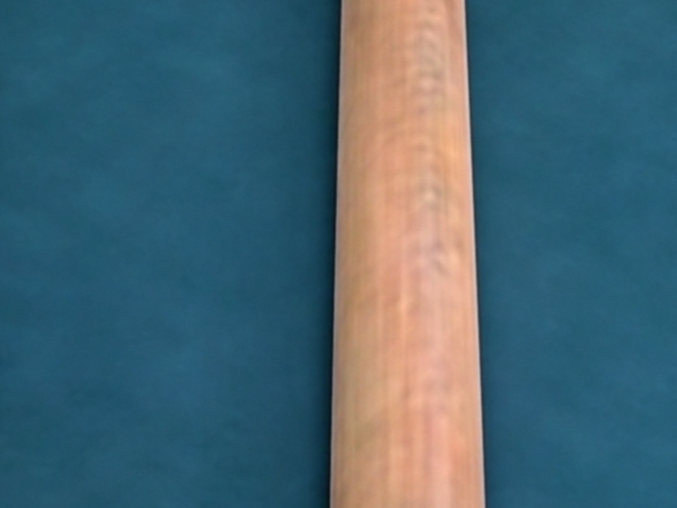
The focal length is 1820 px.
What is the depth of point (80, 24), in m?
0.37
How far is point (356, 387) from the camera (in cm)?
30.2
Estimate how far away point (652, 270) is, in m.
0.36
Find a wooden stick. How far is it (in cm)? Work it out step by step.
Pixel: (413, 78)
Edges: (332, 372), (479, 372)
Span in the image = 479 - 332 = 147 px
Actual span ≈ 2.5 cm
Depth = focal length * actual span / span in the image = 1820 * 2.5 / 147 = 31.0 cm
